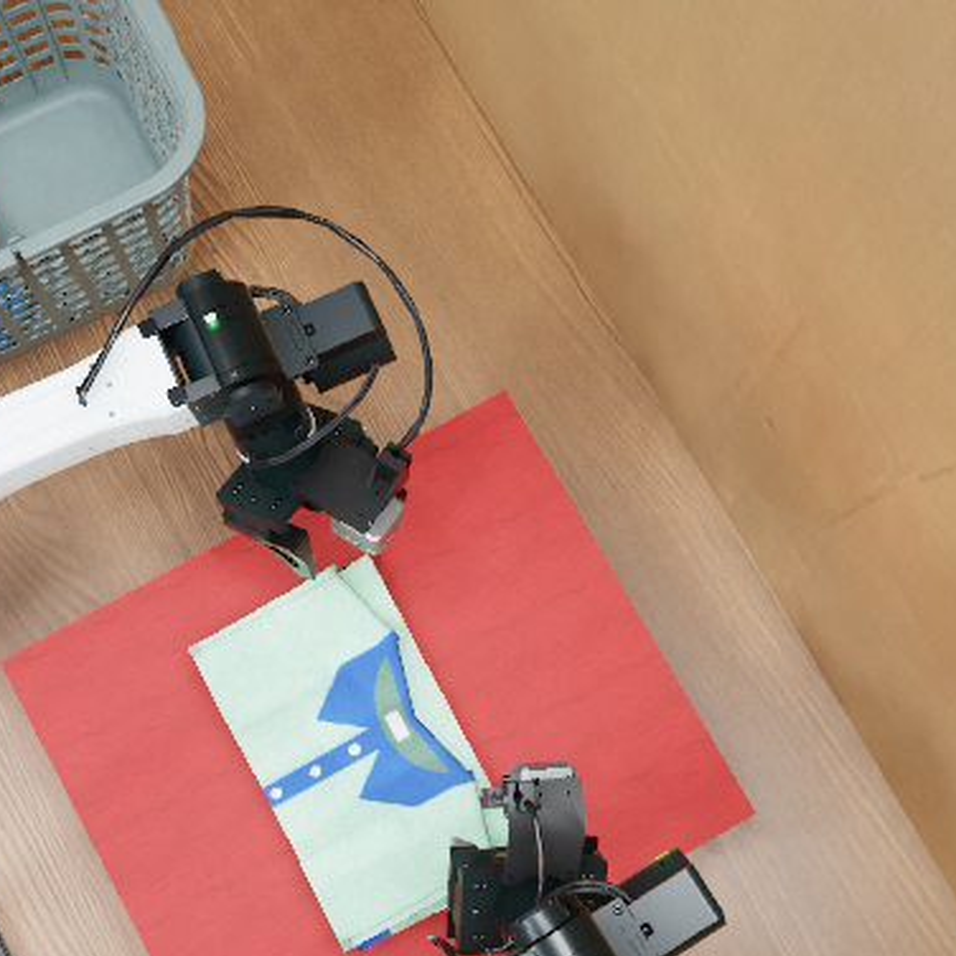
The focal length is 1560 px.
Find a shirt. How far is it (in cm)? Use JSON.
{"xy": [385, 771], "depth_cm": 126.3}
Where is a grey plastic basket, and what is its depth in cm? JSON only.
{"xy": [29, 158], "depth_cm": 146.8}
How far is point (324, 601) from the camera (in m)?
1.28
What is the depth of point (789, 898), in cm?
135.0
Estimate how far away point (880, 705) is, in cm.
128.1
